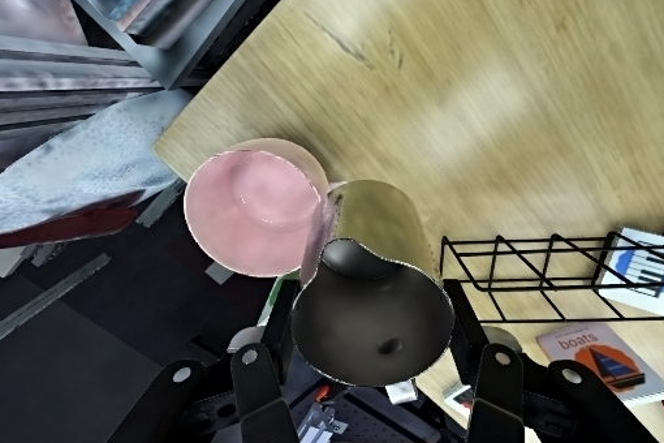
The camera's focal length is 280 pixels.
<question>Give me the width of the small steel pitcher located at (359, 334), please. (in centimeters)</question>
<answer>6.7 centimeters or so.</answer>
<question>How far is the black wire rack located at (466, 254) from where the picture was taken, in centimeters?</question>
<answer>30.1 centimeters.</answer>
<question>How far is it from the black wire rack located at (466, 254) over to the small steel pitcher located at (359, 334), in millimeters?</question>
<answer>Around 185 millimeters, point to point.</answer>
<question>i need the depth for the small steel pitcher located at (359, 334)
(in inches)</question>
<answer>Approximately 6.2 inches.</answer>
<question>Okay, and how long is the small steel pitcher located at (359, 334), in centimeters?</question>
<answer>About 10.2 centimeters.</answer>
